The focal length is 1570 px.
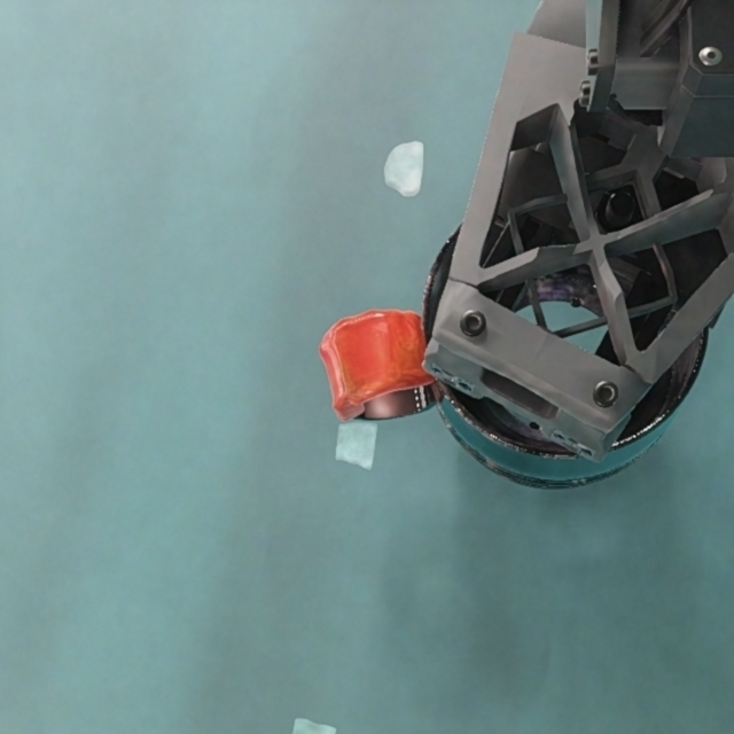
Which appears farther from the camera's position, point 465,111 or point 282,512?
point 465,111

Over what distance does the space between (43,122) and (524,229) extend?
0.756 feet

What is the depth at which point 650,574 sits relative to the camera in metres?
0.47

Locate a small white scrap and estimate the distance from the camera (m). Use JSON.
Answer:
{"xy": [359, 435], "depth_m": 0.488}

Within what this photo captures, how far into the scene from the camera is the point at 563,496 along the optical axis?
0.48m

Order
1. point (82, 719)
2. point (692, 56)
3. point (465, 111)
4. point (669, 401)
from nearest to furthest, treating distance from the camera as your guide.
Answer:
point (692, 56) → point (669, 401) → point (82, 719) → point (465, 111)

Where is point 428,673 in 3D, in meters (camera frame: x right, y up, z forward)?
(0.018, -0.092, 0.469)

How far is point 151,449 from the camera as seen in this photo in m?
0.49

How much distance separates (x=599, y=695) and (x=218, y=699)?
0.371ft

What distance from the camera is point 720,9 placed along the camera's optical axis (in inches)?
9.63

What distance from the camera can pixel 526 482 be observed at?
436 mm

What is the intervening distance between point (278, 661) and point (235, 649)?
13 millimetres

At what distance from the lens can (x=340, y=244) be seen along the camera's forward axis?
0.51 metres

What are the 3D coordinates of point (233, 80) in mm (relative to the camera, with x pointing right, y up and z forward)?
(-44, 95, 521)

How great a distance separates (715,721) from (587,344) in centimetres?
12.0

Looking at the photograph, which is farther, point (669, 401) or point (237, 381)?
point (237, 381)

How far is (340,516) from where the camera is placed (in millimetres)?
482

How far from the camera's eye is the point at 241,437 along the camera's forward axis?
49.0cm
